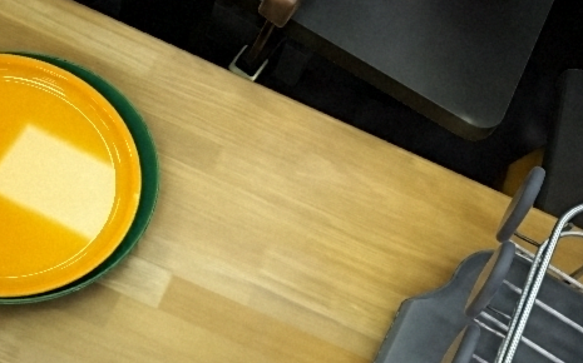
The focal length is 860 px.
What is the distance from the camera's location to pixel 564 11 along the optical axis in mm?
1888

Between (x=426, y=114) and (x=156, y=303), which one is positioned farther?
(x=426, y=114)

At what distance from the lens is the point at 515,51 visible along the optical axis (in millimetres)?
693

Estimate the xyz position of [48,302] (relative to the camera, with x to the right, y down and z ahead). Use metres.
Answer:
(-0.153, 0.076, 0.539)

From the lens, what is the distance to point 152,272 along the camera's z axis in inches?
22.34

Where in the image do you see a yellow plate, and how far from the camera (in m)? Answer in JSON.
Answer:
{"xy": [19, 197], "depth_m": 0.554}

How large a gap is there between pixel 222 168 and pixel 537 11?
0.307 metres

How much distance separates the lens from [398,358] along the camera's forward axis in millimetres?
562

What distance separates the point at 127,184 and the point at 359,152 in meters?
0.182

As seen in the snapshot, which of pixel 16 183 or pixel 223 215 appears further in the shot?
pixel 223 215

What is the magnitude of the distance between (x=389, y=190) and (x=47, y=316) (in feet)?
0.871

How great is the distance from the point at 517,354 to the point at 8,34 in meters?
0.427

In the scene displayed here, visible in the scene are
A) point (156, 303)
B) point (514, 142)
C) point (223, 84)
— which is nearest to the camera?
point (156, 303)

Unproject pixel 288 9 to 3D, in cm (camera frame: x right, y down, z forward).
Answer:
(-0.2, -12.0, 59.5)

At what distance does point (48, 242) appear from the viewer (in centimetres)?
54.7

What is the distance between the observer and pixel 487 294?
47.9 centimetres

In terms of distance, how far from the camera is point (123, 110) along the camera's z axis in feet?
1.984

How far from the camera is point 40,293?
53.7 centimetres
